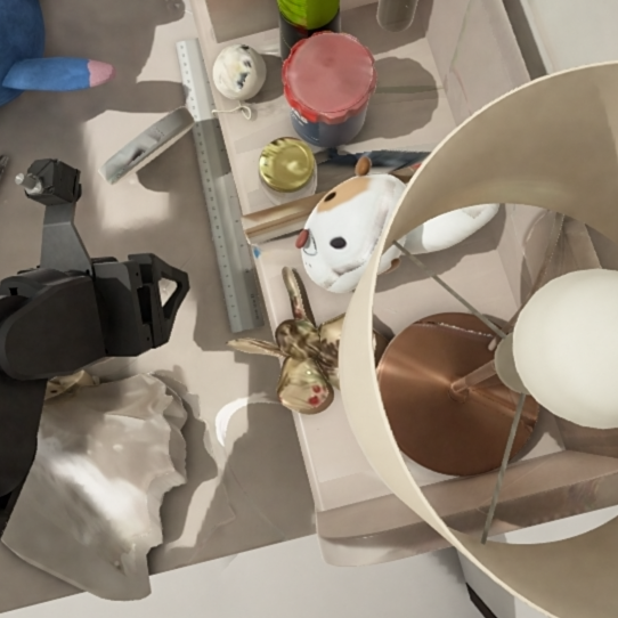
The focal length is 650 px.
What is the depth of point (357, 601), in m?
1.259
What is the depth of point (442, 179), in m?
0.259
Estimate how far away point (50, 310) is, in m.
0.383
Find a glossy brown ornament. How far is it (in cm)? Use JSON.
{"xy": [302, 365], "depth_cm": 47.9}
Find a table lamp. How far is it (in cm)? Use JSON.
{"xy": [442, 412], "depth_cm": 45.1}
